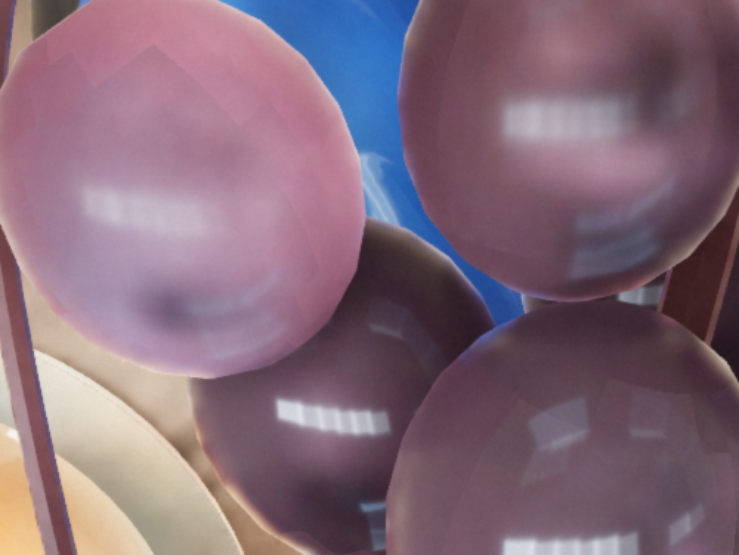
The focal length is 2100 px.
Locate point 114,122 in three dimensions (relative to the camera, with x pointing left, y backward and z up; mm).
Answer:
(12, -101, 7)

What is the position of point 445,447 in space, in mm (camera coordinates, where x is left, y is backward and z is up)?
(-3, -95, -8)

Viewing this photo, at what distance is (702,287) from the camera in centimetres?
11.1

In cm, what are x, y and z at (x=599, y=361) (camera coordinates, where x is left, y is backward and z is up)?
(-1.0, -9.4, -0.4)

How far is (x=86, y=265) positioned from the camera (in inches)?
4.05

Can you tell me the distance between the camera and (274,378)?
0.371 feet

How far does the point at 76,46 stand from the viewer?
0.339ft

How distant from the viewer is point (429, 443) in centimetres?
9.6

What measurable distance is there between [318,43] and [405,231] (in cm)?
4.3

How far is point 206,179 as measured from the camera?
10.1 centimetres

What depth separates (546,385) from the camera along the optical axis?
0.306 feet

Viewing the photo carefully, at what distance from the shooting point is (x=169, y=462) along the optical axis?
0.218 meters

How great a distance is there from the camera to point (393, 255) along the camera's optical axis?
116 mm
